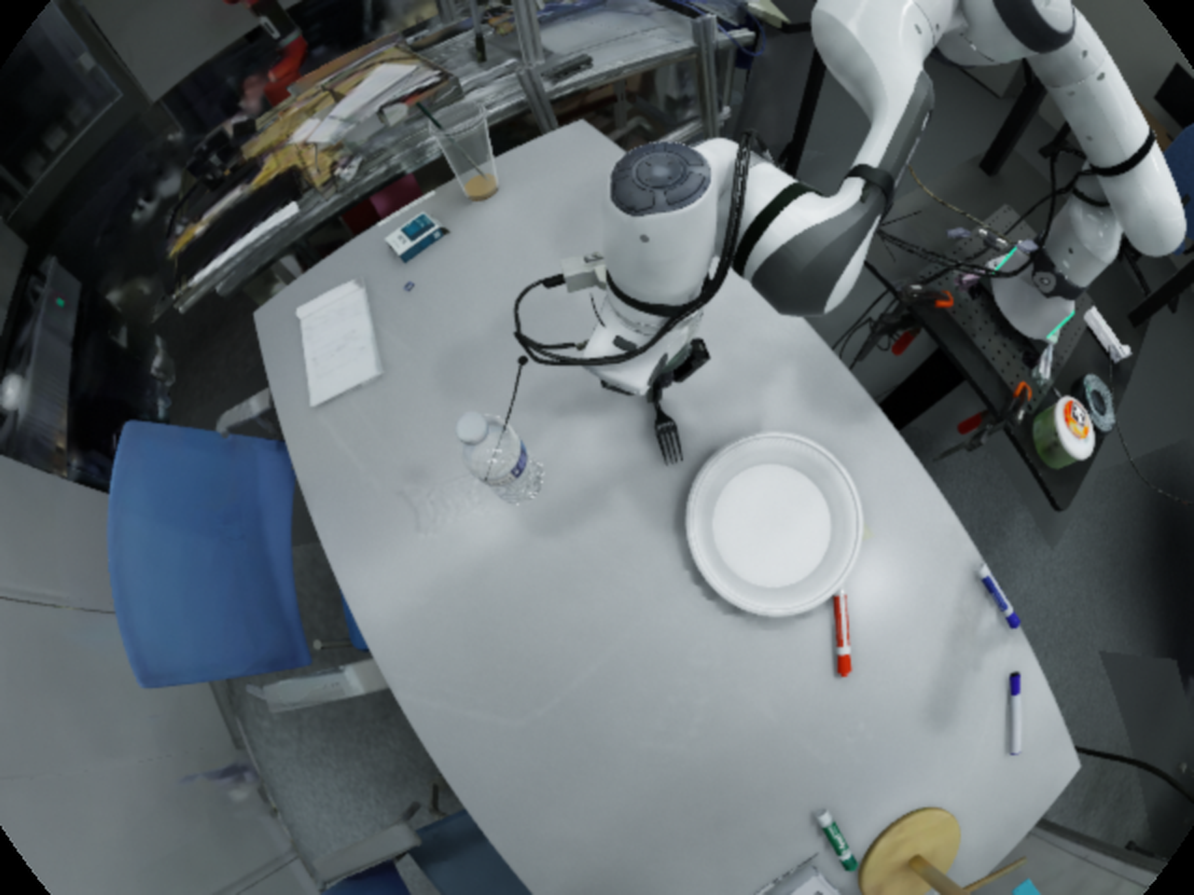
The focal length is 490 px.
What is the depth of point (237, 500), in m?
0.74
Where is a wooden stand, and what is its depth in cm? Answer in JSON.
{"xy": [900, 862], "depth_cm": 39.0}
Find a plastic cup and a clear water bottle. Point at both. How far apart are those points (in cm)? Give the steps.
Plastic cup: pixel (461, 118), depth ~ 62.6 cm
Clear water bottle: pixel (500, 450), depth ~ 45.0 cm
Offset in the image plane ~ 53.6 cm
Depth offset = 62.6 - 45.0 = 17.6 cm
Straight-line distance = sqrt(offset in the image plane**2 + depth offset**2) = sqrt(53.6**2 + 17.6**2) = 56.4 cm
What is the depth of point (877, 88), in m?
0.27
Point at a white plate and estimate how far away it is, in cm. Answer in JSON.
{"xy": [749, 508], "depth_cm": 57.6}
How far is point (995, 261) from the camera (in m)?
0.61
